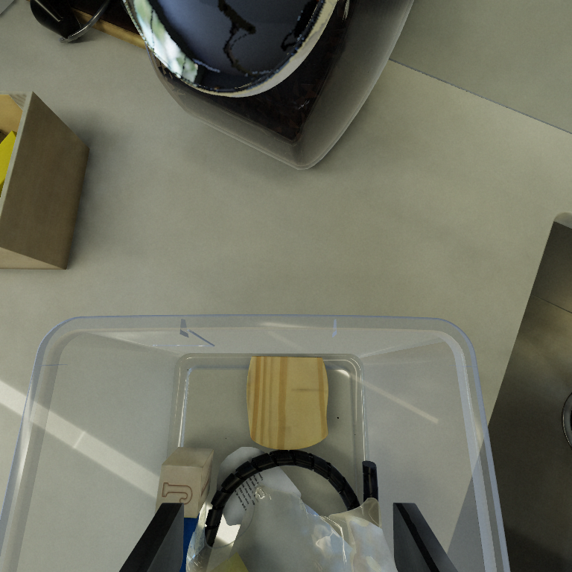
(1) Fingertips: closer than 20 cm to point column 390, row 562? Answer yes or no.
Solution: Yes.
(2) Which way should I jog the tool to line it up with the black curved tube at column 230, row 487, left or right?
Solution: Left.
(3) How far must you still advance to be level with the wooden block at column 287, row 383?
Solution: Roughly 10.8 cm.
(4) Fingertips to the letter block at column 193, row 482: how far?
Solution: Roughly 10.6 cm.
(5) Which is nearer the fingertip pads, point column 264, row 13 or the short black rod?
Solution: The short black rod.
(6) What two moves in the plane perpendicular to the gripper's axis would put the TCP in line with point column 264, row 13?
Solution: 1.1 cm left, 21.7 cm up.
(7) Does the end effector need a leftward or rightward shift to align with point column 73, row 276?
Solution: Left.
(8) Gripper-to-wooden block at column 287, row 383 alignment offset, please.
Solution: 0.0 cm left, 1.5 cm up.
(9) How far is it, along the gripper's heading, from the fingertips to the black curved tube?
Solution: Roughly 9.3 cm.
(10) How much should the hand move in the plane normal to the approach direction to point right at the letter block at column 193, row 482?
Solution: 6.3 cm left, 4.0 cm down.
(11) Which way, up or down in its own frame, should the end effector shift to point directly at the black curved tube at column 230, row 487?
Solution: Down.
